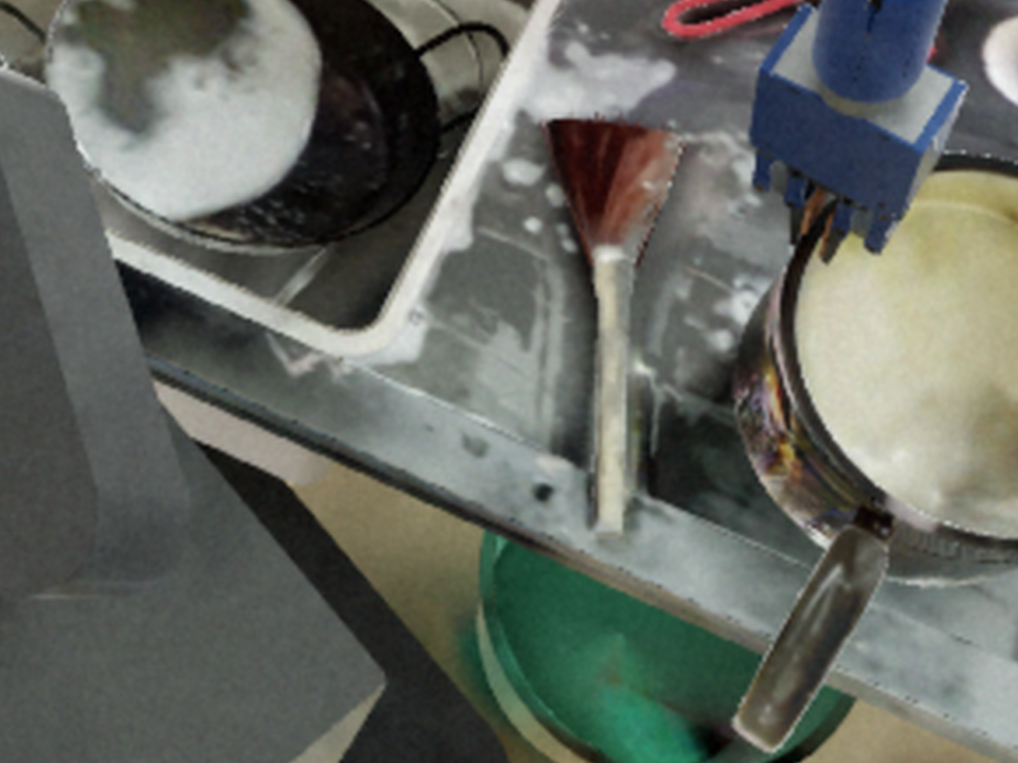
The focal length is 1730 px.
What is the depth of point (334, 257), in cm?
144.4
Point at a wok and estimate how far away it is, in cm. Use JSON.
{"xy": [183, 68], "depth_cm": 142.1}
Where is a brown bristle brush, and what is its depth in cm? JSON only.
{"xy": [585, 159], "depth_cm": 108.4}
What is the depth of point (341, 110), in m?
1.491
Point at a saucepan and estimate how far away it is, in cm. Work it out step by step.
Location: (956, 358)
Edges: (790, 262), (997, 577)
Span in pixels = √((997 - 790)² + (577 - 262)²) = 377 px
True span ≈ 20.4 cm
Distance from the camera = focal length · true span / span in pixels = 1730 · 20.4 / 377 = 93.6 cm
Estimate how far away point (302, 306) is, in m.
1.424
